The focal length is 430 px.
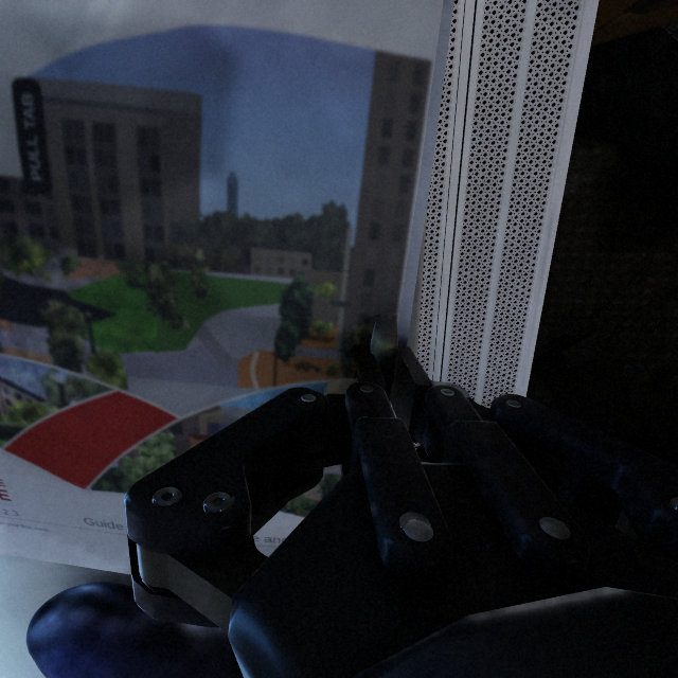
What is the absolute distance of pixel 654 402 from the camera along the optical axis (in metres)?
1.012

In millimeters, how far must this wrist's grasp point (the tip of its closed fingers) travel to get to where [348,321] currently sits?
23

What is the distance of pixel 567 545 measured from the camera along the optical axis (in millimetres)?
71

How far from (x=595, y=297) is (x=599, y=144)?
31.0 cm

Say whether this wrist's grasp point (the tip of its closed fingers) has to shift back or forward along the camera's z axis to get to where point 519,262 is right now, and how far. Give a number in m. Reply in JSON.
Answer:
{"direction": "forward", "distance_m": 0.158}

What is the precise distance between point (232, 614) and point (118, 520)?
0.176 meters

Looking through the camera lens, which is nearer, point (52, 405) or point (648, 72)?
point (52, 405)

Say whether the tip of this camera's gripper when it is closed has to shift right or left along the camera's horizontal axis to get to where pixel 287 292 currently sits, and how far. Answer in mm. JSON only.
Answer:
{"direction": "left", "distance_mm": 35}

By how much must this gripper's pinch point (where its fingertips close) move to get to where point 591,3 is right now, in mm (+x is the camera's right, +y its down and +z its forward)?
(140, -218, 91)

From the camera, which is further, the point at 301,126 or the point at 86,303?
the point at 86,303

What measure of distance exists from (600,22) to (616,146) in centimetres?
38.0

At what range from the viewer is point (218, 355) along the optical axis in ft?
0.563

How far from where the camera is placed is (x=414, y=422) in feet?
0.460

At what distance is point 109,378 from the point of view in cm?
17.7

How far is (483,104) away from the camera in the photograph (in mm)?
295

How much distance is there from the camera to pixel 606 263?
0.907 meters

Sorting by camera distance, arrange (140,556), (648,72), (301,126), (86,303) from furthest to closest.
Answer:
(648,72) → (86,303) → (301,126) → (140,556)

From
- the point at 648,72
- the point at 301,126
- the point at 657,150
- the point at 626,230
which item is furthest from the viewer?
the point at 626,230

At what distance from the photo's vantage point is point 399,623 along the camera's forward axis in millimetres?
62

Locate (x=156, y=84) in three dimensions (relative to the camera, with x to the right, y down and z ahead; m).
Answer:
(-0.060, -0.083, 0.140)

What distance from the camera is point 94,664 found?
0.758ft

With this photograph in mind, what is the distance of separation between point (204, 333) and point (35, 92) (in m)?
0.096

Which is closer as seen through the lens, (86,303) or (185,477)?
(185,477)

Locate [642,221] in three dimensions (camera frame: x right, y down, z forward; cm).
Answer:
(61.7, -23.8, 86.9)

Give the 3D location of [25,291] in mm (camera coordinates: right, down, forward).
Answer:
(-122, -18, 166)

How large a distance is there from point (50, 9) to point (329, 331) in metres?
0.137

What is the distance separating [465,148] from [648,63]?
0.648m
